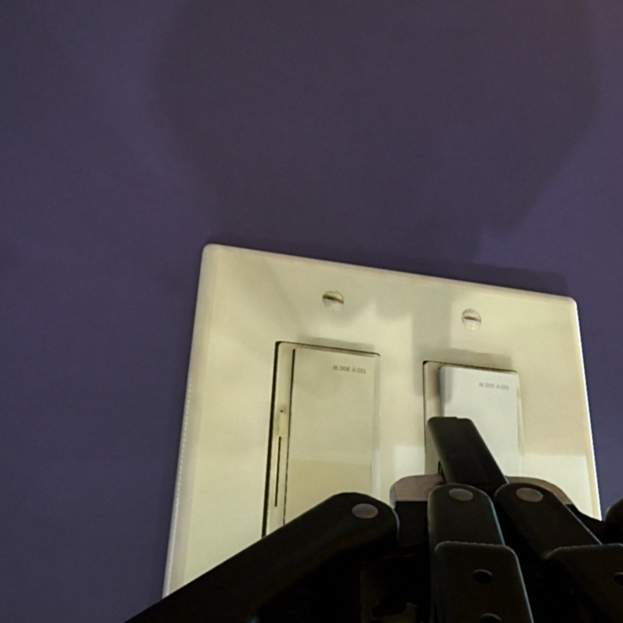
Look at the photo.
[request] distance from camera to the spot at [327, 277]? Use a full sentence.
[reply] The camera sees the spot at [327, 277] at a depth of 20.2 centimetres.
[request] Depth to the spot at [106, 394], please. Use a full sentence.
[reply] The camera sees the spot at [106, 394] at a depth of 17.7 centimetres.
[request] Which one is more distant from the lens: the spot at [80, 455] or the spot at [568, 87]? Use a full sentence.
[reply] Seen from the camera, of the spot at [80, 455] and the spot at [568, 87] the further one is the spot at [568, 87].
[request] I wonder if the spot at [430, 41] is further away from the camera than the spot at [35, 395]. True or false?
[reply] True.
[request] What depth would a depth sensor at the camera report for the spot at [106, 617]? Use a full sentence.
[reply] The scene depth at the spot at [106, 617] is 15.8 centimetres.
